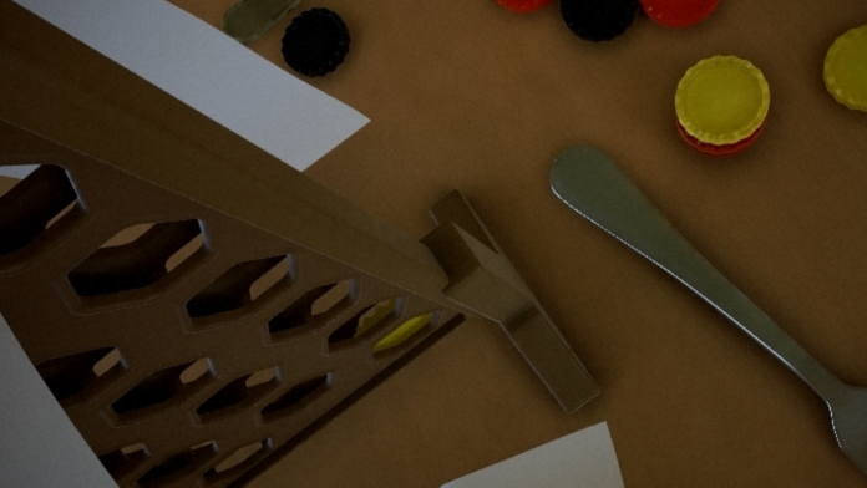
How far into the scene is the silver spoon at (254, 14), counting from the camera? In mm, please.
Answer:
384mm
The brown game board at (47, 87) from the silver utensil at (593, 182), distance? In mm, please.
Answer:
241mm
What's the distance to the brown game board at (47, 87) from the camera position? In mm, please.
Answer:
97mm
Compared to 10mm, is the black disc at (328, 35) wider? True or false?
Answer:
True
